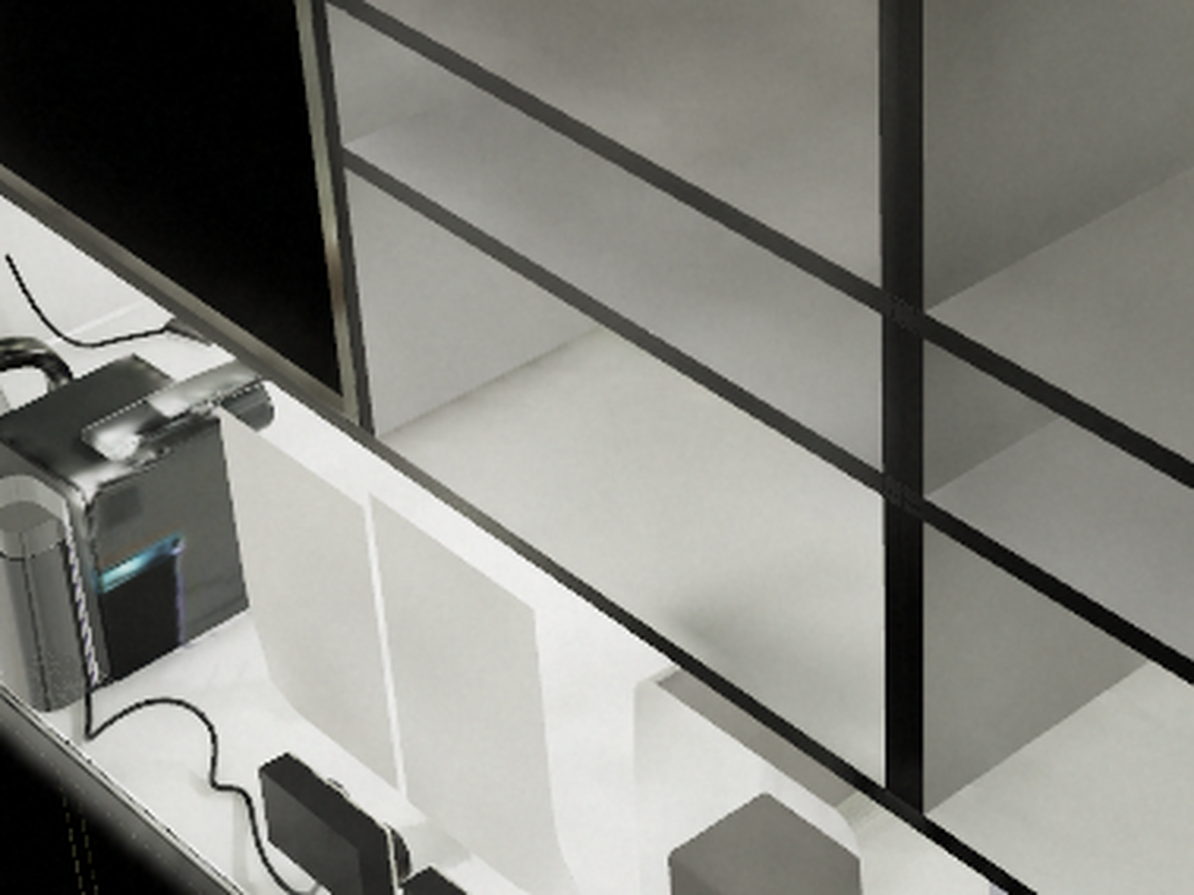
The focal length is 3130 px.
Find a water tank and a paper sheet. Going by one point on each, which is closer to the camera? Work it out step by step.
Water tank: at (14, 578), depth: about 303.3 cm
Paper sheet: at (329, 685), depth: about 260.0 cm
Depths: 260.0 < 303.3
Closer: paper sheet
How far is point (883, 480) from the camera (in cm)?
191.9
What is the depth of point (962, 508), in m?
1.887
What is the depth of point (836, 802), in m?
2.113
